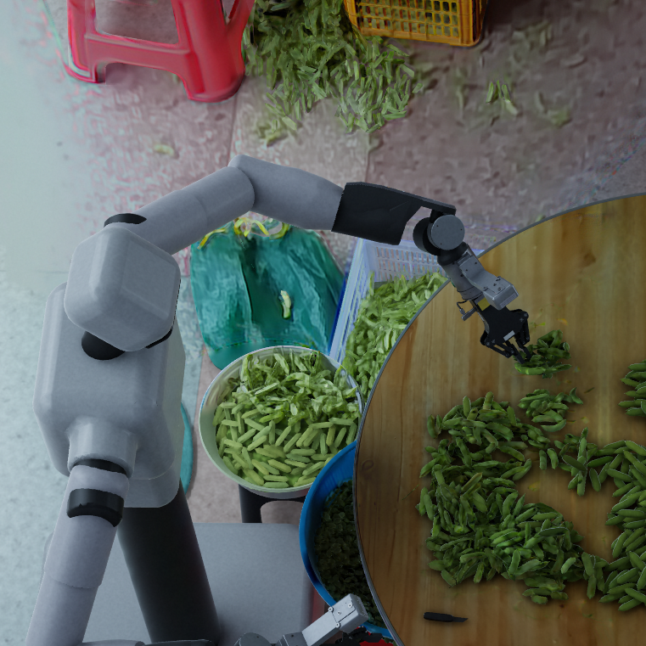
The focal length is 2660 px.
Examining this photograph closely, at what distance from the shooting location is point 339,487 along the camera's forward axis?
15.265ft

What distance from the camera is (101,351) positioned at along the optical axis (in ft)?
13.124

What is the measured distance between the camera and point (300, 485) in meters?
4.904

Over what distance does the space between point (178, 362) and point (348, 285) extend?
122.2 centimetres

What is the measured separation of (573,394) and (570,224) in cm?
35.8

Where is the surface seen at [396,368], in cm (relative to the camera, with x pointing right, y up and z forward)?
(12.6, -7.9, 456.4)

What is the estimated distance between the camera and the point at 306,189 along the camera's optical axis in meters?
4.366

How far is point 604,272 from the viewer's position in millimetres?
4634

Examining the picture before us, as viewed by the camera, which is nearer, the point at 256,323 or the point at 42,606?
the point at 42,606

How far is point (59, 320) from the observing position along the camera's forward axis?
4060 millimetres

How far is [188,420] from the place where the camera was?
5.417 meters

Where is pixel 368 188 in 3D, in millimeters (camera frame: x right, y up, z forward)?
(75, 220, 4382)

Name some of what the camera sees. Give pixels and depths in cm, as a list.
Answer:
- red plastic stool [200,8]: 566.1 cm
- green pods [294,438]: 492.6 cm
- orange crate [469,5]: 578.0 cm

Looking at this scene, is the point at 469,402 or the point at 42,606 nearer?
the point at 42,606

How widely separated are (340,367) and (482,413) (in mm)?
582

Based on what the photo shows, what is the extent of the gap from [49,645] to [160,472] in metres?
0.324

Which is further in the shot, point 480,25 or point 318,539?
point 480,25

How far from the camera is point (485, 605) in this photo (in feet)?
14.126
